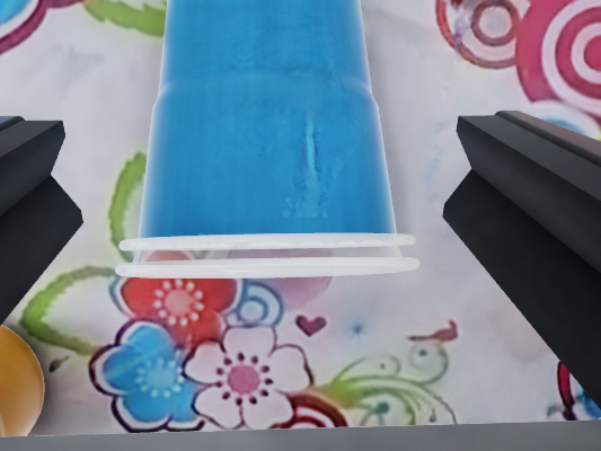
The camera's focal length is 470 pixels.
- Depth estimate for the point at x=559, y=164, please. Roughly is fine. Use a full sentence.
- The camera is separated from the point at x=559, y=164 by 7 centimeters.
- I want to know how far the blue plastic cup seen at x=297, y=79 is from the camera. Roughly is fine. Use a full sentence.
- The depth at the blue plastic cup seen at x=297, y=79 is 10 centimeters.
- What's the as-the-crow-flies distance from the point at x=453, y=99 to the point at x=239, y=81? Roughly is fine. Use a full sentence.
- Measured in 3D, the distance from the point at x=453, y=99 to the point at x=239, y=81 is 9 centimeters.
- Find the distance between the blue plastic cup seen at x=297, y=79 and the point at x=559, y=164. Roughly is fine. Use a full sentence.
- Going straight from the blue plastic cup seen at x=297, y=79 to the point at x=559, y=164 covers 5 centimeters.
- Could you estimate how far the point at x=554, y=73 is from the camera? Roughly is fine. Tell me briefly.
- The depth of the point at x=554, y=73 is 17 centimeters.
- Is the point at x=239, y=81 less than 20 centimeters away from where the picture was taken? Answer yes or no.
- Yes
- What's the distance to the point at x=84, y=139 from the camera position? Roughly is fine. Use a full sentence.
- Looking through the camera, the point at x=84, y=139 is about 16 centimeters away.
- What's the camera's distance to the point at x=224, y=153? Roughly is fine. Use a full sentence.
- The point at x=224, y=153 has a depth from the camera of 10 centimeters.
